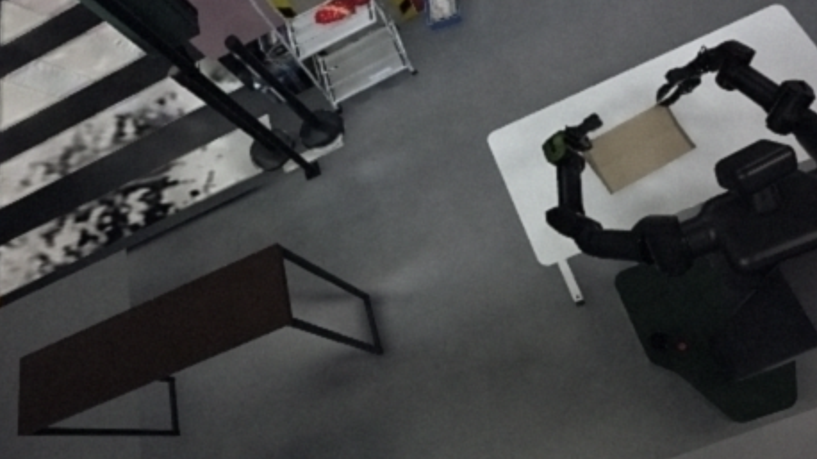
How much length does the tan rectangular sheet seen at (641, 136) have? Say it as you would aloud.

thirty-five centimetres

would the tan rectangular sheet seen at (641, 136) be more than 30 centimetres across
Write 1 for yes and 0 for no.

0

